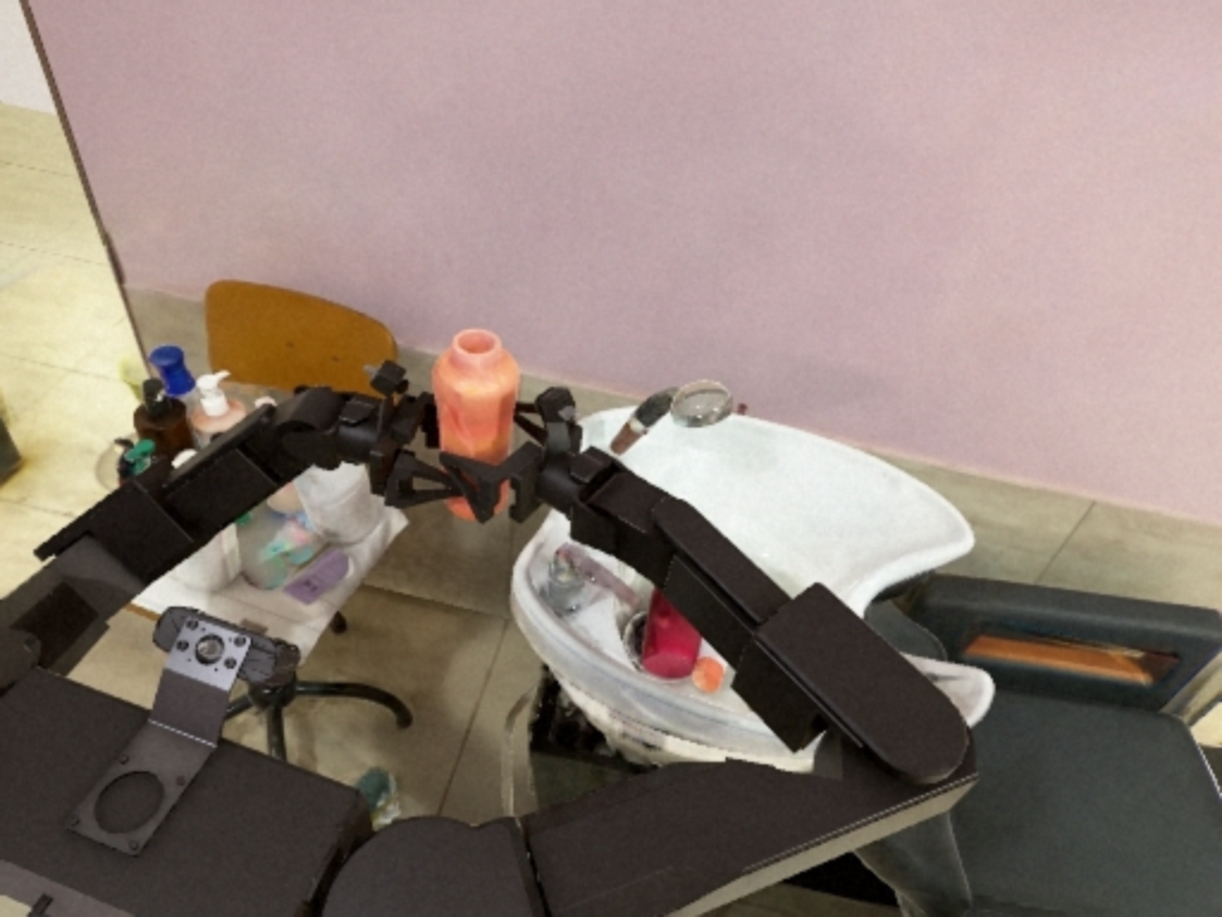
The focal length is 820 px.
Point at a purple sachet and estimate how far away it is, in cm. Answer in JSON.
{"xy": [323, 569], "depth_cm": 133.7}
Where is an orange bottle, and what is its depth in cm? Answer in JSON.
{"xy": [466, 411], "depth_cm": 78.5}
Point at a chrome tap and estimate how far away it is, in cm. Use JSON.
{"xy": [566, 562], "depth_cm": 89.5}
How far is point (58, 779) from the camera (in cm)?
52.7
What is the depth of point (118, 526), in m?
0.885
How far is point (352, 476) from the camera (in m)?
1.303
